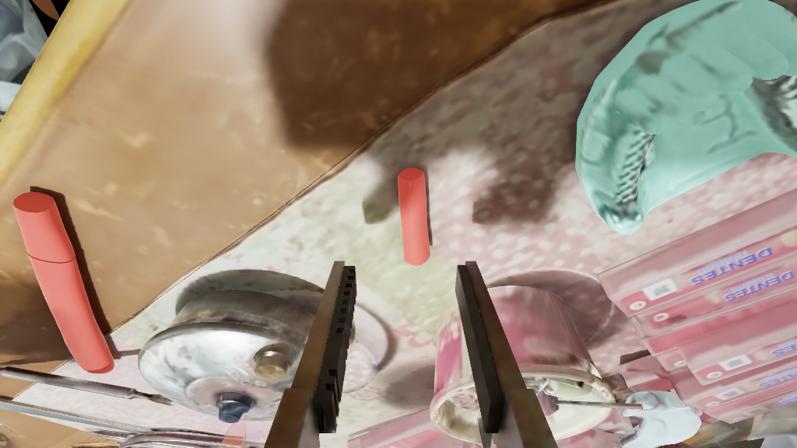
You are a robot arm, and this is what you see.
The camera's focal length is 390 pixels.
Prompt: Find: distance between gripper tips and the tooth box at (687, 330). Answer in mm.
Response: 150mm

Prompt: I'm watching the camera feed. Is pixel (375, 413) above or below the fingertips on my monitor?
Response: below

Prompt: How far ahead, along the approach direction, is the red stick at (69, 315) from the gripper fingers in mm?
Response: 32mm

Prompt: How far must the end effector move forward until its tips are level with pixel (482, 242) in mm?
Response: 32mm

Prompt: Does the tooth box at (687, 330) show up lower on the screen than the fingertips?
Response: yes

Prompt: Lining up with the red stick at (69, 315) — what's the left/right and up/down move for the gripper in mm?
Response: left 159mm, down 45mm

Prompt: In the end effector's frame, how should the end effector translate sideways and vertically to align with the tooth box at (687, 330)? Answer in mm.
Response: right 137mm, down 53mm

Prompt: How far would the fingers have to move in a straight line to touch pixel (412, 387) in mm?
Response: 148mm

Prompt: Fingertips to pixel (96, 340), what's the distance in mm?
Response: 178mm

